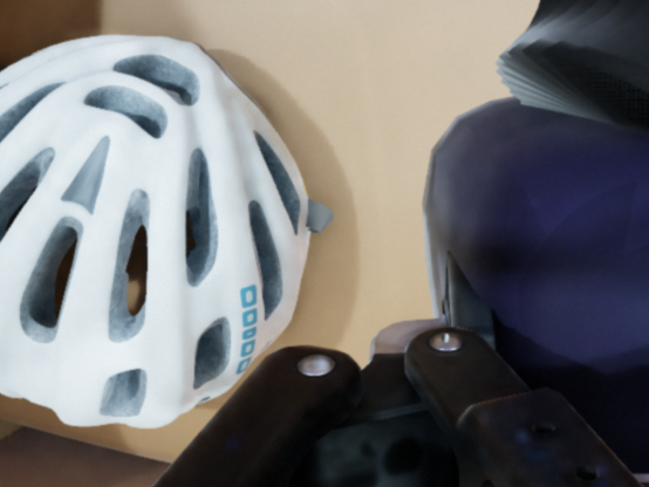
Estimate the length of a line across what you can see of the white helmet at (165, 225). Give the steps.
True span ≈ 21.3 cm
Opposite edges: (165, 36), (165, 424)
Apparent span = 424 − 36 = 388 px
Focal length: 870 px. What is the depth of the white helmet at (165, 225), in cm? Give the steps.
Depth = focal length × true span / apparent span = 870 × 21.3 / 388 = 47.8 cm
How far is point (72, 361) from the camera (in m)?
0.448
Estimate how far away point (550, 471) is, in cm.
8.8
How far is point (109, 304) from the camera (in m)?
0.436
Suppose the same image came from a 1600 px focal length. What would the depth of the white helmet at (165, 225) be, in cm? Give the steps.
Depth = focal length × true span / apparent span = 1600 × 21.3 / 388 = 87.8 cm
